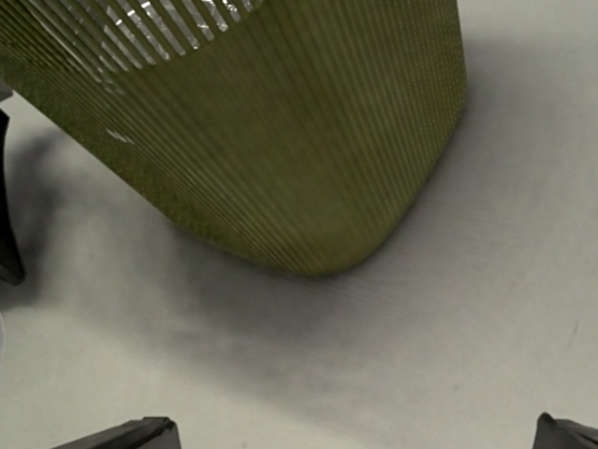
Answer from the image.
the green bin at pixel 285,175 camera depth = 32.1 cm.
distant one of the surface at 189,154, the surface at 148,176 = The surface at 148,176.
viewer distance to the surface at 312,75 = 28.9 cm.
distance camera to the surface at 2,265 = 47.0 cm.
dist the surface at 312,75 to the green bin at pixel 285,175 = 5.3 cm.
